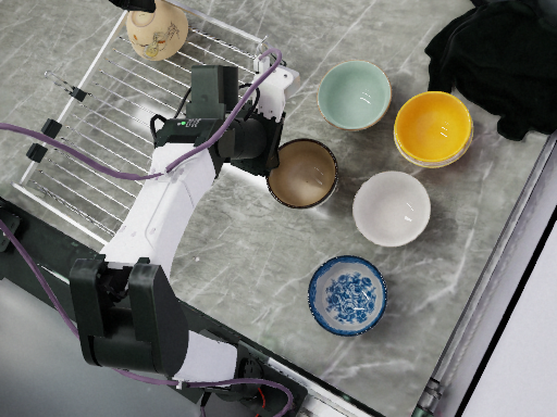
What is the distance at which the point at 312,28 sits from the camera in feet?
3.664

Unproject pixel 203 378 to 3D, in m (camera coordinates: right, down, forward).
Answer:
(-0.092, 0.210, 0.784)

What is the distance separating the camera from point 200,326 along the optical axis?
3.453 ft

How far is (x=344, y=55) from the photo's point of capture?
1090 mm

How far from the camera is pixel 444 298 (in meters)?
0.961

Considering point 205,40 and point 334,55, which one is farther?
point 205,40

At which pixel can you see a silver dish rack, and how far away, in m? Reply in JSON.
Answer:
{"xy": [48, 127], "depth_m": 1.119}

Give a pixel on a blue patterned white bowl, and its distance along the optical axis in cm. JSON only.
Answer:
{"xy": [357, 283], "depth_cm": 98.8}

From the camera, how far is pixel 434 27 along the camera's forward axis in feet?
3.468

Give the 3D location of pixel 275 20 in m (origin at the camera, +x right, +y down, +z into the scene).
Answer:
(-0.005, -0.338, 1.140)

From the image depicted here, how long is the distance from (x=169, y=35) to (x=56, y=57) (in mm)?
294

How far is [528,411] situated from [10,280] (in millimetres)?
1113

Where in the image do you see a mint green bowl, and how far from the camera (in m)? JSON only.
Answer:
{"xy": [353, 100], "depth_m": 1.055}

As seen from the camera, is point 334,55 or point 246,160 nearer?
point 246,160

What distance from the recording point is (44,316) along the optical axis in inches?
44.65

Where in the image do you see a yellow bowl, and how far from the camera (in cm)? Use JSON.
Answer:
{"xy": [437, 123], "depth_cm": 99.4}

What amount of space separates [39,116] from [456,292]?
83.8cm

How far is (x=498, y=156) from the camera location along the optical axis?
3.230 feet

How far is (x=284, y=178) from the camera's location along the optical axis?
1028 mm

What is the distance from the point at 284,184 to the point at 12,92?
0.617 meters

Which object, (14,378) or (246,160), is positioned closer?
(246,160)
